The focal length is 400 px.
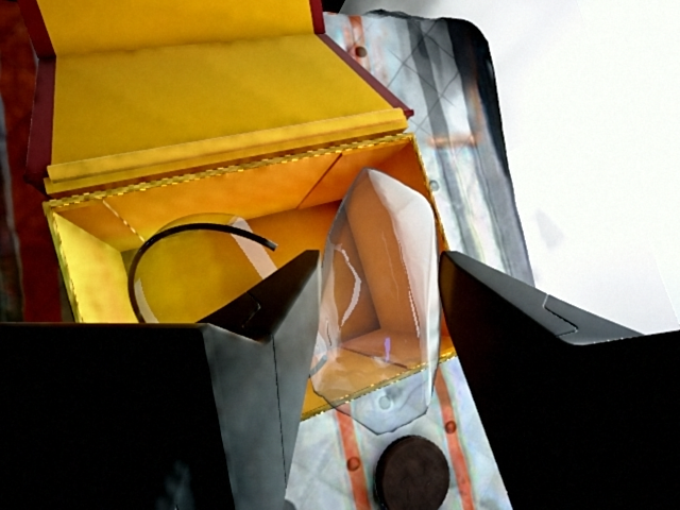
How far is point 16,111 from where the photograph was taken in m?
0.21

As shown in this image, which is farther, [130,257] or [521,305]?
[130,257]

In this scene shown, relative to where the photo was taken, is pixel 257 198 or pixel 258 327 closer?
pixel 258 327

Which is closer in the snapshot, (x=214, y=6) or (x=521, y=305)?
(x=521, y=305)

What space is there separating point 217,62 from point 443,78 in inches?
7.00

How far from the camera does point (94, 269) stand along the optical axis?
0.15 metres

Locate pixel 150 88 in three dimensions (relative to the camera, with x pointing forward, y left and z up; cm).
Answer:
(16.4, 7.8, 6.8)

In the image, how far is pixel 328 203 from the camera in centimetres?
25.0

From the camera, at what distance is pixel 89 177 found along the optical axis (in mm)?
126

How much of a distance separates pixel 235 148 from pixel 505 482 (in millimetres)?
123

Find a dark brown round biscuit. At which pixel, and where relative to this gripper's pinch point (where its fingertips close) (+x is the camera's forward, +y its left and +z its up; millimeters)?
[415, 471], offset (127, -36, -126)

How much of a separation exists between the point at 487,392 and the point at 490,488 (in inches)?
9.17

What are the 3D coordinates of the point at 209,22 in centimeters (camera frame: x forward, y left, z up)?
(19.9, 6.5, 11.6)

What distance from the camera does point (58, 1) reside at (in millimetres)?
175

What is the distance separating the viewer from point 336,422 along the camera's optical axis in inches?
9.46

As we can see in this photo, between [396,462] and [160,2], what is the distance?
27.4 centimetres

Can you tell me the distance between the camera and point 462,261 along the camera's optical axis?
0.320 ft

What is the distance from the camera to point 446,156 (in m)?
0.29
